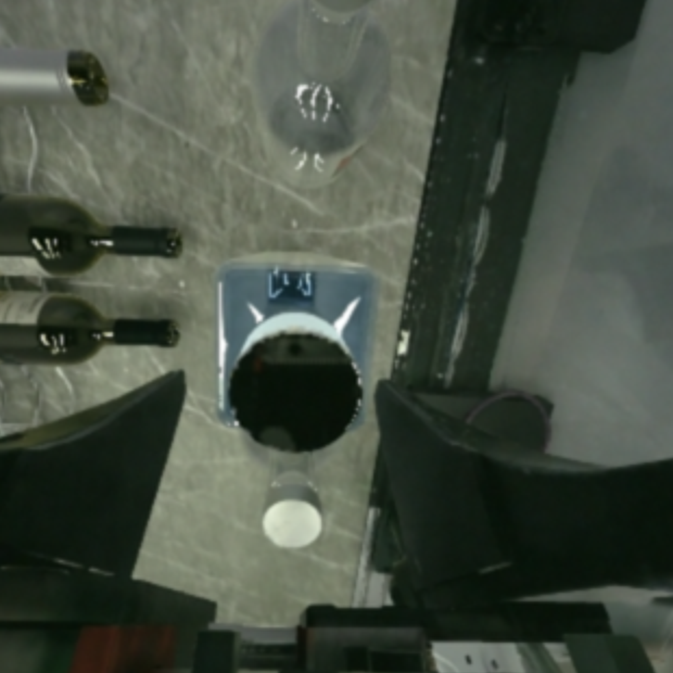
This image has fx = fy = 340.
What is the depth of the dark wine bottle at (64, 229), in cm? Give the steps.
Actual span ≈ 7.2 cm
Opposite edges: (62, 277), (66, 198)
Apparent span = √((66 - 62)² + (277 - 198)²) = 79 px
Distance = focal length × actual span / apparent span = 340 × 7.2 / 79 = 31.0 cm
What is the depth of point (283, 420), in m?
0.086
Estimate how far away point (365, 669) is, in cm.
8.2
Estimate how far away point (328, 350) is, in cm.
8.1
